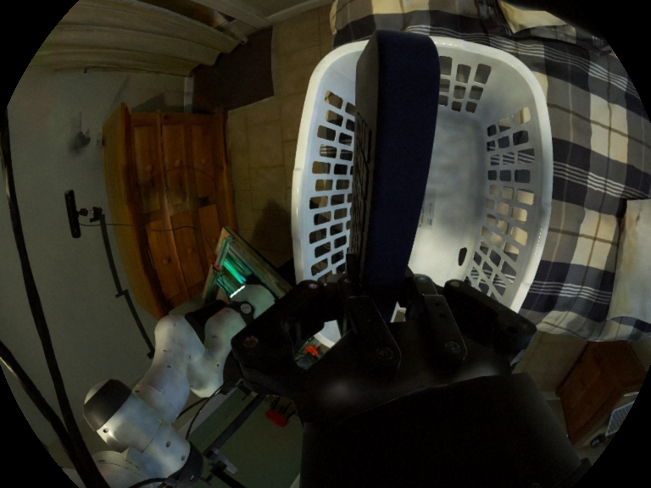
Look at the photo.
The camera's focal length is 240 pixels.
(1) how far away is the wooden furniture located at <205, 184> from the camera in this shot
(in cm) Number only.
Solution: 147.9
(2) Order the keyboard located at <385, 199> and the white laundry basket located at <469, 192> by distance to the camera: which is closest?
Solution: keyboard
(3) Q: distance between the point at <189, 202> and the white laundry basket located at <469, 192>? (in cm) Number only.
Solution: 153.9
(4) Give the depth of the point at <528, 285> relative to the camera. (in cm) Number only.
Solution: 27.3
